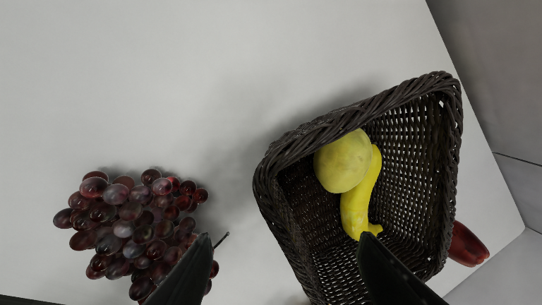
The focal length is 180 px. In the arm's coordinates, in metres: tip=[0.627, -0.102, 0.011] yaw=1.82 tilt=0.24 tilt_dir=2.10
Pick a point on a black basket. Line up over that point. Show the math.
Black basket: at (434, 228)
Where the gripper would land: (270, 201)
Error right in the picture ≈ 0.219 m
Error up in the picture ≈ -0.093 m
Picture right, in the arm's axes = (cos(yaw), sin(yaw)) = (cos(1.82), sin(1.82)) = (-0.247, 0.969)
Picture up, in the arm's axes = (-sin(yaw), cos(yaw)) = (-0.969, -0.247)
Move = error right × picture right + error up × picture up = 0.219 × (-0.247, 0.969) + (-0.093) × (-0.969, -0.247) = (0.036, 0.235) m
New position = tip + move = (0.627, -0.102) + (0.036, 0.235) = (0.663, 0.133) m
Distance to move = √(0.036² + 0.235²) = 0.238 m
Lined up before the move (within 0.02 m)? 0.238 ≥ 0.02, so no
